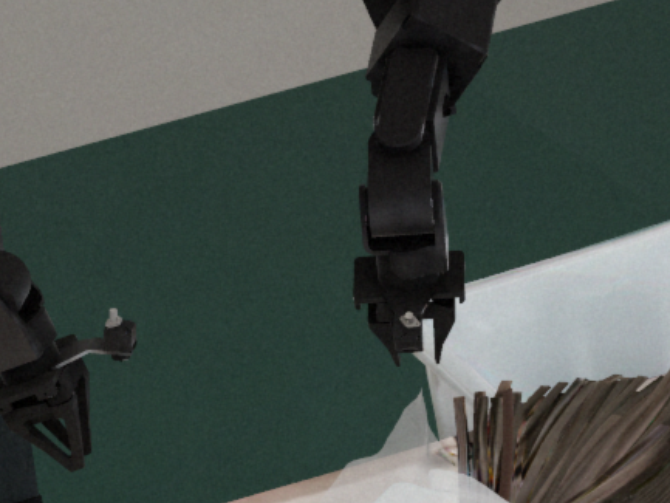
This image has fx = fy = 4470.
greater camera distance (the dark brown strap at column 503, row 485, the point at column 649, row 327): The point at column 649, row 327.
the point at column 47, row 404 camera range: 3.99 m.
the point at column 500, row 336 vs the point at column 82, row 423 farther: The point at column 500, row 336.
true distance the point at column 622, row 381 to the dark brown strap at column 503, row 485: 0.21 m.
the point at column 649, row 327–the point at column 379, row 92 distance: 0.71 m.
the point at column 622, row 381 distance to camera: 4.26 m.
